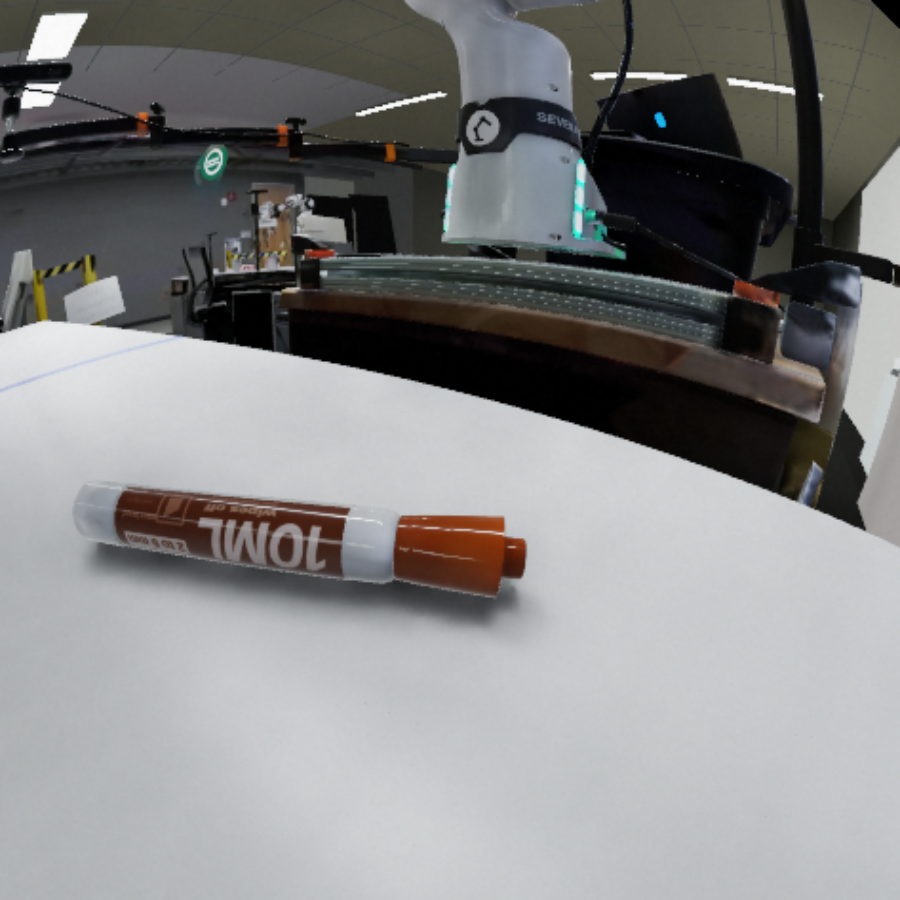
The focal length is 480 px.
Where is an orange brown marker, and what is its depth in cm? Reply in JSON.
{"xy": [206, 533], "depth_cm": 10.6}
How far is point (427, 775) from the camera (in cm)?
6.8
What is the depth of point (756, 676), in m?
0.08
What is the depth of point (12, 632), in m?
0.09
